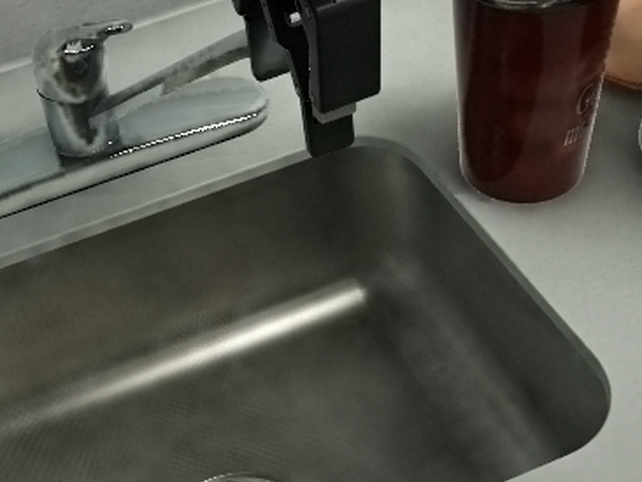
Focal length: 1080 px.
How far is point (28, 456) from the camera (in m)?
0.735
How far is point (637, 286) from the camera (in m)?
0.574
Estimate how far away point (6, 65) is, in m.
0.825
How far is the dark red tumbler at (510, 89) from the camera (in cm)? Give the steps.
Real size ≈ 7.7 cm
Edge pixels: (456, 90), (601, 89)
Size in pixels = √((601 − 456)² + (90 − 89)²) = 145 px
Distance from the camera = focal length × real size / size in pixels = 1080 × 7.7 / 145 = 57.4 cm
